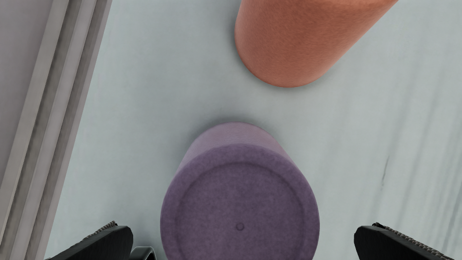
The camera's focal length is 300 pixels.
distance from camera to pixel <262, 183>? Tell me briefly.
4.4 in, roughly.
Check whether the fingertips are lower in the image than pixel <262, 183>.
Yes.
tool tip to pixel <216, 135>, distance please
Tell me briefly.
2.2 in, roughly.
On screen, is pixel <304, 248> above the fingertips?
No.
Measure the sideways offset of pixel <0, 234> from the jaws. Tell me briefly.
Something like 8.6 in to the left.
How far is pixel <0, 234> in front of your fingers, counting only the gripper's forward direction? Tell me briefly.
Pixel <0, 234>: 3.4 in.
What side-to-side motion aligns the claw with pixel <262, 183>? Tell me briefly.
0.3 in to the right, more or less.
